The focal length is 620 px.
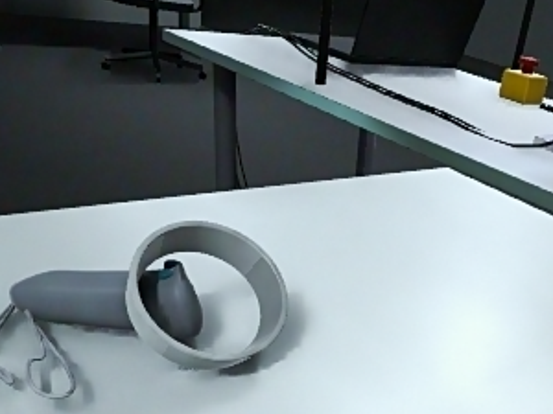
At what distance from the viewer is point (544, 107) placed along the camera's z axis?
3.878 ft

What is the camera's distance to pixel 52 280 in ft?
1.299

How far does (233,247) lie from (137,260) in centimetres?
6.4

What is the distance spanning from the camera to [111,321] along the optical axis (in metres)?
0.387

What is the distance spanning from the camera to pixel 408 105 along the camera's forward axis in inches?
41.18

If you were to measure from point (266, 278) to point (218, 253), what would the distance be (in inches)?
1.34

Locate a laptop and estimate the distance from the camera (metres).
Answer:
(432, 32), 1.425 metres

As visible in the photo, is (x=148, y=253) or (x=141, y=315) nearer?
(x=141, y=315)

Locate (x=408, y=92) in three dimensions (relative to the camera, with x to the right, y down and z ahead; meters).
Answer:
(0.243, -0.211, 1.153)

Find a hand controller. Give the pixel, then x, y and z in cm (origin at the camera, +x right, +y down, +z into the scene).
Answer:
(155, 313), at (-6.7, 6.2, 37.8)

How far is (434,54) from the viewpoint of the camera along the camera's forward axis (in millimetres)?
1472

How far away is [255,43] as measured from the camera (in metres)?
1.435

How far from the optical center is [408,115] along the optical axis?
3.217ft

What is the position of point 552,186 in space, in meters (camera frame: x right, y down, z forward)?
(0.332, -0.030, 0.711)

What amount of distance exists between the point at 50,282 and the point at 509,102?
1.043 meters

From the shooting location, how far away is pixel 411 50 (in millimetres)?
1430

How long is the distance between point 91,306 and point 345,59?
1.086 metres
